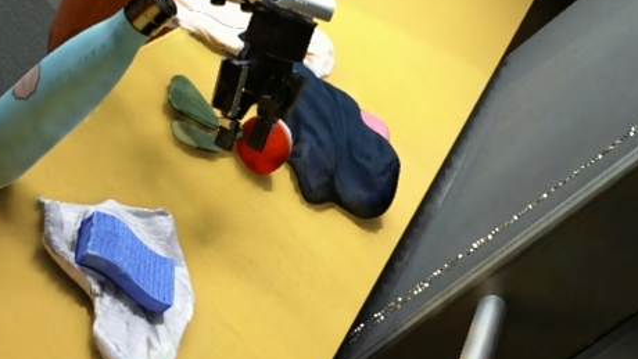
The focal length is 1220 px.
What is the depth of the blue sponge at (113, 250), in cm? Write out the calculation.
Physical size ≈ 11.4 cm
Edges: (79, 229), (174, 290)
Size in pixels = √((174 − 79)² + (290 − 229)²) = 113 px
Distance from the camera = focal length × physical size / size in pixels = 1220 × 11.4 / 113 = 123.1 cm
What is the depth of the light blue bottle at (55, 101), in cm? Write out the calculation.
Physical size ≈ 6.6 cm
Edges: (28, 72), (77, 125)
Size in pixels = √((77 − 28)² + (125 − 72)²) = 72 px
Distance from the camera = focal length × physical size / size in pixels = 1220 × 6.6 / 72 = 111.8 cm
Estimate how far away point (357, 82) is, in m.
2.195
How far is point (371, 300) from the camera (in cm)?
196.0
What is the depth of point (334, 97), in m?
1.834
